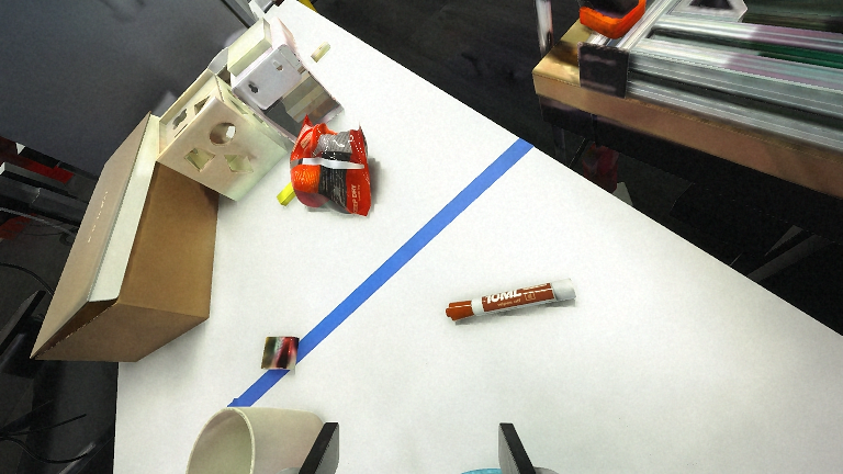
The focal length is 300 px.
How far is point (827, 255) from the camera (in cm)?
24.3
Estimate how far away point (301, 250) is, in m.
0.46
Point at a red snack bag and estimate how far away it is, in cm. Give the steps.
Location: (328, 158)
Edge pixels: (327, 208), (336, 132)
Apparent size = sqrt((336 - 327)^2 + (208 - 132)^2) = 77 px
Physical size: about 11.0 cm
Depth = focal length * physical size / apparent size = 300 * 11.0 / 77 = 42.9 cm
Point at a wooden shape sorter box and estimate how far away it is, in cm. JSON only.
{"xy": [255, 144], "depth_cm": 54.1}
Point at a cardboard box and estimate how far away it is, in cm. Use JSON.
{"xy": [127, 221], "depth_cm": 45.6}
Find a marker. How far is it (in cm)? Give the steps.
Location: (544, 291)
Edge pixels: (472, 307), (573, 287)
Apparent size = sqrt((573 - 472)^2 + (307 - 287)^2) = 103 px
Physical size: about 9.2 cm
Depth = focal length * physical size / apparent size = 300 * 9.2 / 103 = 26.8 cm
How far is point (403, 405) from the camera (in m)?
0.30
